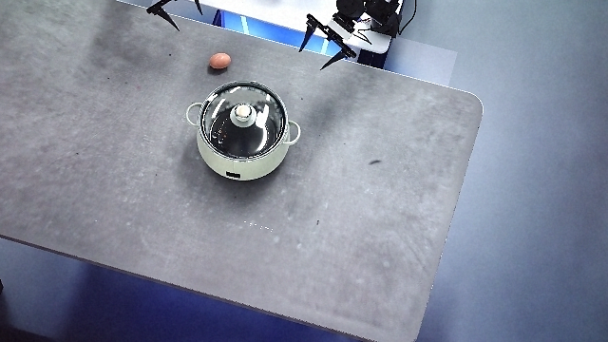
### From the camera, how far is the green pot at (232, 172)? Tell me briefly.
Maybe 14.9 feet.

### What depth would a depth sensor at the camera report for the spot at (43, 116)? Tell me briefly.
It's 15.3 feet away.

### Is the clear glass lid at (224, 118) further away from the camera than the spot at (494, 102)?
No

